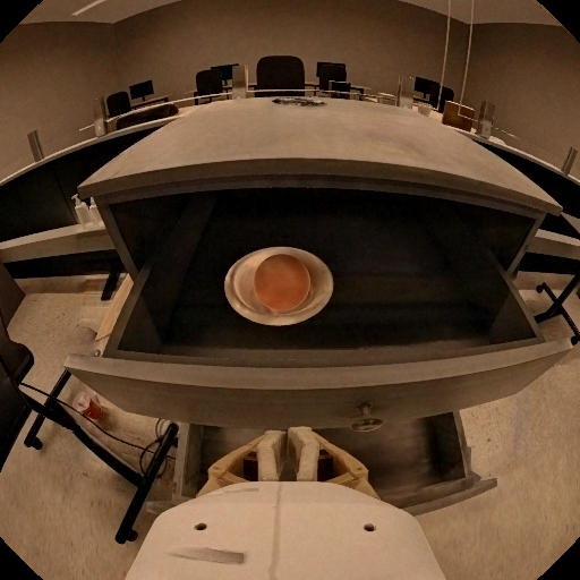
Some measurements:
What's the depth of the spot at pixel (161, 321) in this frame, in millimetres?
337 millimetres
Which is closer: the spot at pixel (257, 273), the black table at (169, 440)?
the spot at pixel (257, 273)
Range to the spot at pixel (262, 297), in millimetres?
341 millimetres
The orange at (279, 282) and the black table at (169, 440): distance, in millimetres?
720 millimetres
The spot at pixel (305, 222) and the orange at (279, 282): which one is nearer to the camera?
the orange at (279, 282)
Along the viewing direction, how far away is the spot at pixel (355, 233), in millimetres?
510 millimetres
Depth estimate for the spot at pixel (446, 163), please. I need it in millimetres.
228 millimetres
What's the z-distance of the spot at pixel (281, 233) from the camera, in millimetres?
508 millimetres
